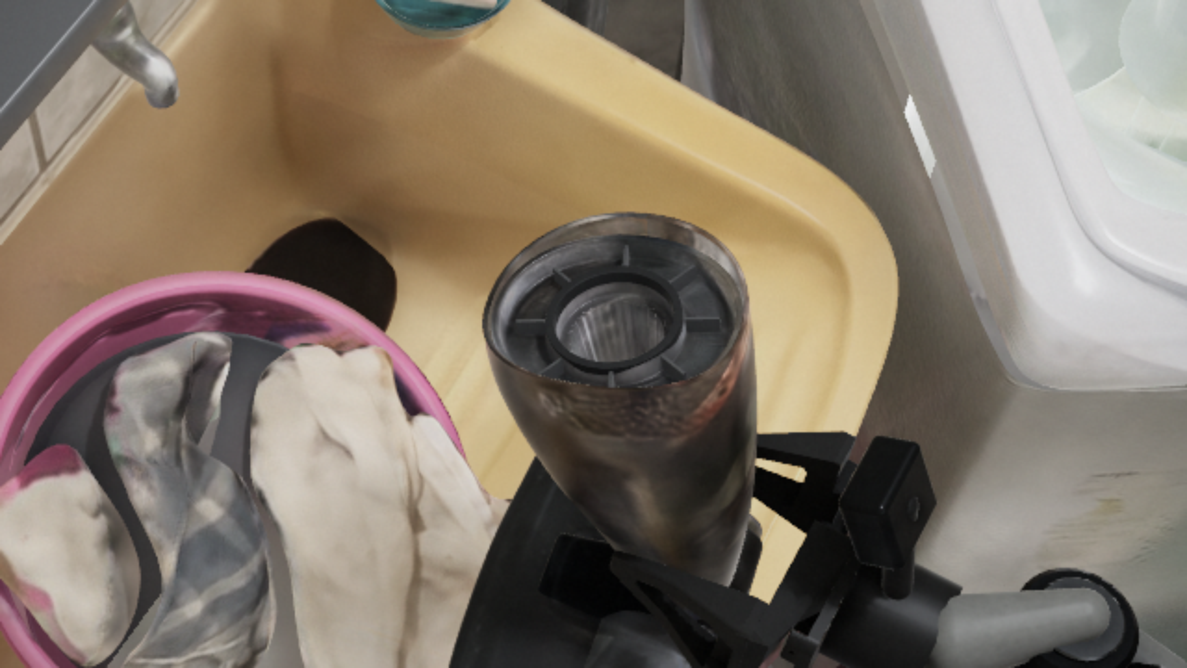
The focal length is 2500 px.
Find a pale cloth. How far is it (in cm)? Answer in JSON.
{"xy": [91, 563], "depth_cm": 127.6}
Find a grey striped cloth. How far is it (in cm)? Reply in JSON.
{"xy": [214, 513], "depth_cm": 125.9}
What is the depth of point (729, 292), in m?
1.071
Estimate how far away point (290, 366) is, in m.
1.340
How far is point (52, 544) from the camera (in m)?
1.264
